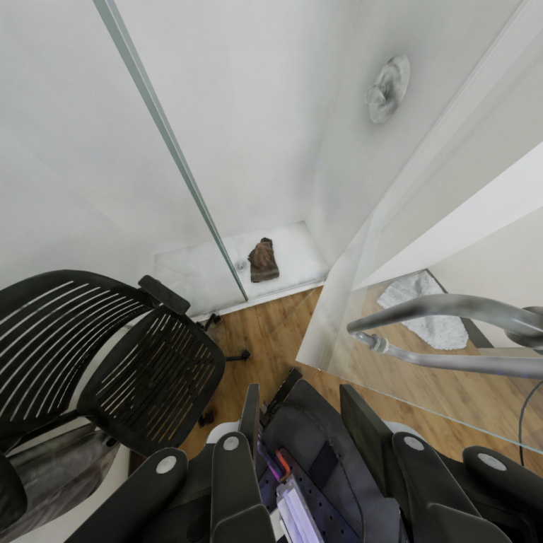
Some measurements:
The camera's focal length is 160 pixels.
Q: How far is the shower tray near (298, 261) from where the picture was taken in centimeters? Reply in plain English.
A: The shower tray near (298, 261) is at a depth of 145.8cm.
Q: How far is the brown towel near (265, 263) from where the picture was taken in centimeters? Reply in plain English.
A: The brown towel near (265, 263) is at a depth of 141.2cm.
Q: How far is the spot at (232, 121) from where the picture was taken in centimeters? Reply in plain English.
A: The spot at (232, 121) is at a depth of 84.4cm.
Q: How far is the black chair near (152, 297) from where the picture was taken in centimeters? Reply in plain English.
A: The black chair near (152, 297) is at a depth of 62.8cm.
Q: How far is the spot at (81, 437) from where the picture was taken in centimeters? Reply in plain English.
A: The spot at (81, 437) is at a depth of 57.0cm.
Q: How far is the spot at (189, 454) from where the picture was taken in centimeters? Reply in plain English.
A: The spot at (189, 454) is at a depth of 89.1cm.
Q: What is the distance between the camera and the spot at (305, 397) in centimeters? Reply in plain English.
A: The photo places the spot at (305, 397) at a depth of 41.1cm.
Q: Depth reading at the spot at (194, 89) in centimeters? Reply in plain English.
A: The photo places the spot at (194, 89) at a depth of 71.1cm.
